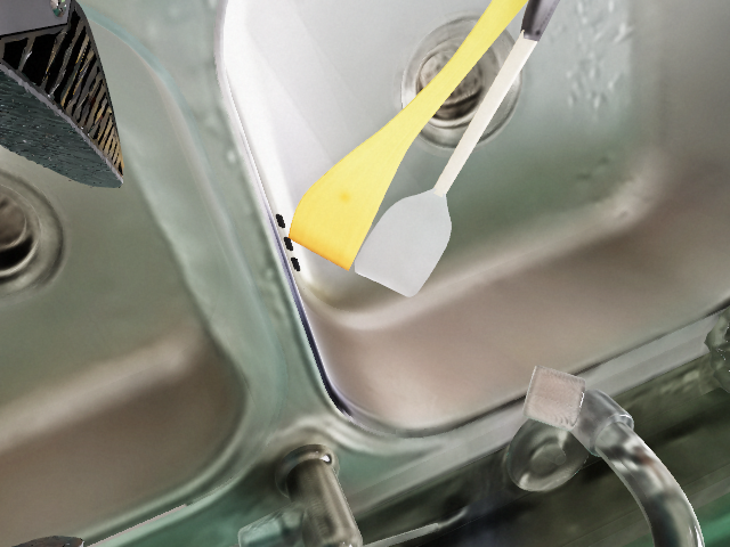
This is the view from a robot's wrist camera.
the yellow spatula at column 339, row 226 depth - 0.55 m.
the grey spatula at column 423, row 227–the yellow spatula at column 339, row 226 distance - 0.08 m.
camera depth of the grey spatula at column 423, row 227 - 0.58 m.
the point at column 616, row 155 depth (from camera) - 0.63 m.
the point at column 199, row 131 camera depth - 0.34 m.
